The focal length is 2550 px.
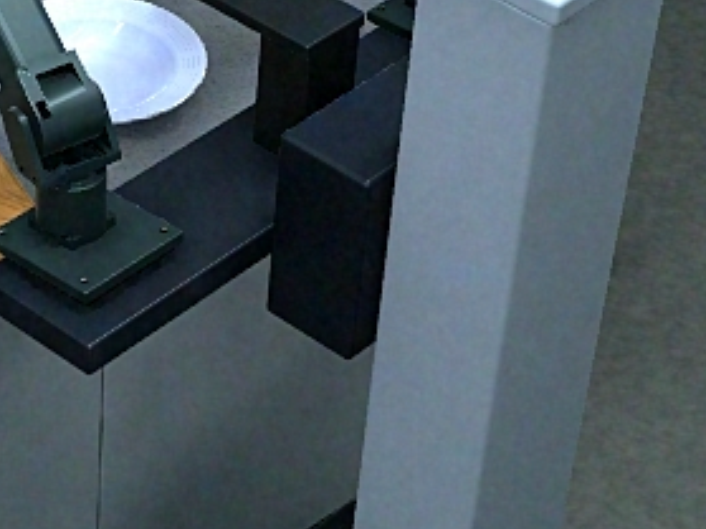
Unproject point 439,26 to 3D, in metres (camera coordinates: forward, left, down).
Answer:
(2.012, -0.068, -0.188)

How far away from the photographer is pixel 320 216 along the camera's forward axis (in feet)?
7.134

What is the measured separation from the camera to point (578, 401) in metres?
2.335

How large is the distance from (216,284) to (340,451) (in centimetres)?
89.9

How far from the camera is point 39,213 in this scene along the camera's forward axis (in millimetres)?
2138

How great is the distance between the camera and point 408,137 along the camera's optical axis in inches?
82.45

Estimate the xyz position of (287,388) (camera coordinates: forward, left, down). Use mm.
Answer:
(2891, 75, 141)

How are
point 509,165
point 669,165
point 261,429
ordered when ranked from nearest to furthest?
point 509,165
point 261,429
point 669,165

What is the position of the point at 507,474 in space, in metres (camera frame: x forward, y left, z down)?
(2.284, -0.138, 0.188)

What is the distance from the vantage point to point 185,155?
2.286 m

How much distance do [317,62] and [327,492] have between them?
98.0 cm

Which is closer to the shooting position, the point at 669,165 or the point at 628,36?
the point at 628,36

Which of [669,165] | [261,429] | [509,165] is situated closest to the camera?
[509,165]

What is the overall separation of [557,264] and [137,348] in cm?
62.4

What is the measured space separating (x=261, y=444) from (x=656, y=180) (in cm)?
114.8

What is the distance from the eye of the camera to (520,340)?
216.6cm

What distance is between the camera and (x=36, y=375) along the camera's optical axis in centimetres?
252.2

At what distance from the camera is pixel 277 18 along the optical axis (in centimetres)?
222.3

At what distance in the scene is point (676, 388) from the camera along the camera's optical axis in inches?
137.67

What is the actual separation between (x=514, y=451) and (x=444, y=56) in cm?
42.1

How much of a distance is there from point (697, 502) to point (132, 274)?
137.5 cm

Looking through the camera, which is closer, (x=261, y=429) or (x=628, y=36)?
(x=628, y=36)
